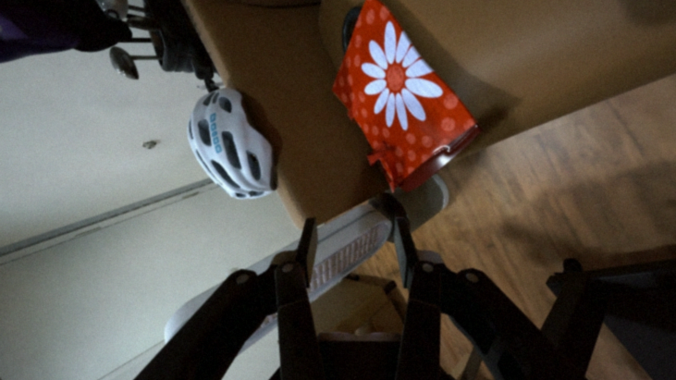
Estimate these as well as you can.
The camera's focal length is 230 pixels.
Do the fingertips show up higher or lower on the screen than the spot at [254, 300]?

In the picture, the fingertips appear higher than the spot at [254, 300].

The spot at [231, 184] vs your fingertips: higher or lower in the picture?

In the picture, the spot at [231, 184] appears higher than the fingertips.

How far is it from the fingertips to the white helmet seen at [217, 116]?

Around 0.395 m to the white helmet seen at [217, 116].

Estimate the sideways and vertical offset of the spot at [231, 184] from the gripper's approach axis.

The sideways and vertical offset from the gripper's axis to the spot at [231, 184] is 0.241 m to the left and 0.109 m down.

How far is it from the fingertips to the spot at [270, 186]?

Around 0.382 m to the spot at [270, 186].

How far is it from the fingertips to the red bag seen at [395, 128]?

Around 0.299 m to the red bag seen at [395, 128].

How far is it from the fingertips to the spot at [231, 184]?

Around 0.383 m to the spot at [231, 184].

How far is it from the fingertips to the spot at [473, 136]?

Around 0.247 m to the spot at [473, 136].

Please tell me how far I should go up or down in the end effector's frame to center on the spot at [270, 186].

The up/down move of the end effector in its own frame that lines it up with the spot at [270, 186] is 0.131 m down.

